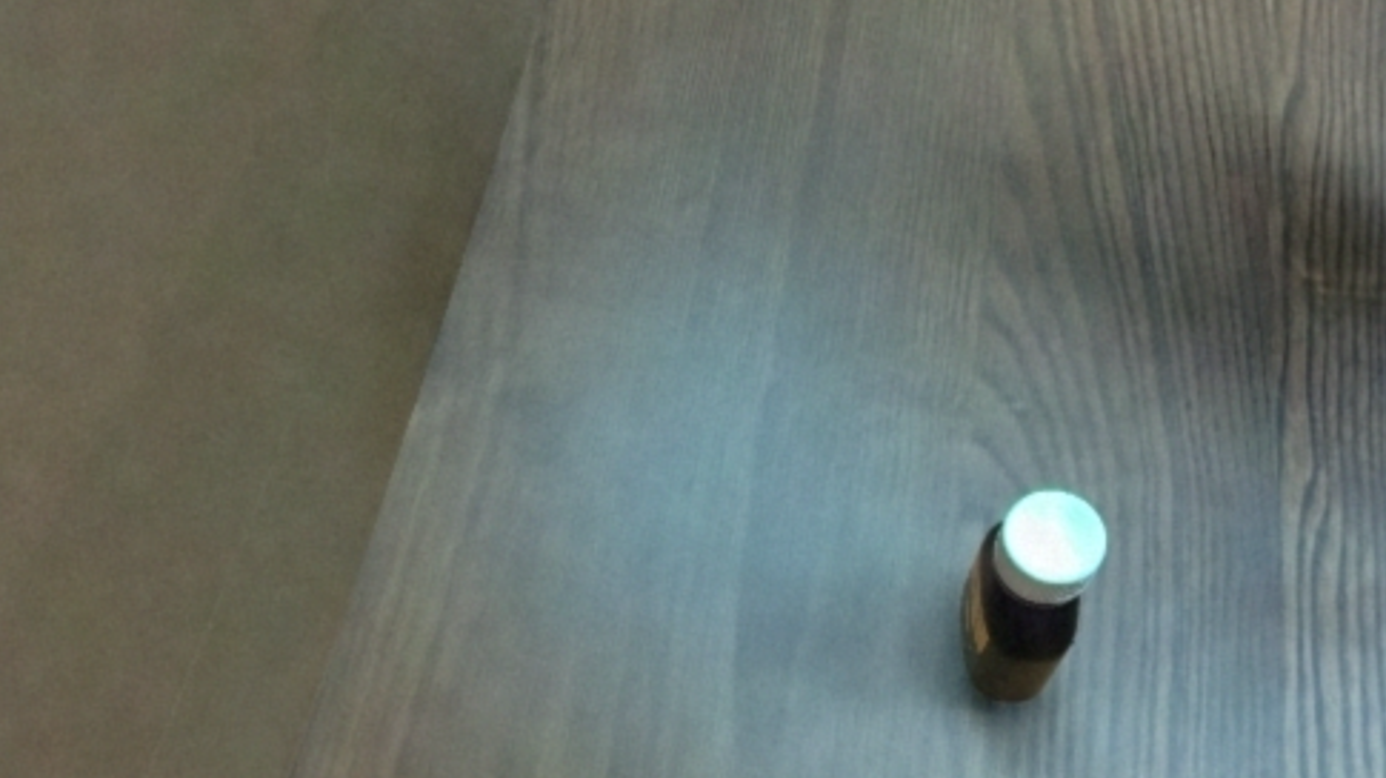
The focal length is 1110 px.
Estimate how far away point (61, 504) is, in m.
0.299
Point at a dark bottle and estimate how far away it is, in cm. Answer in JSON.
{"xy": [993, 622], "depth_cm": 36.3}
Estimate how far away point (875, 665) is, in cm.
43.0
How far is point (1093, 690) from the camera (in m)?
0.417
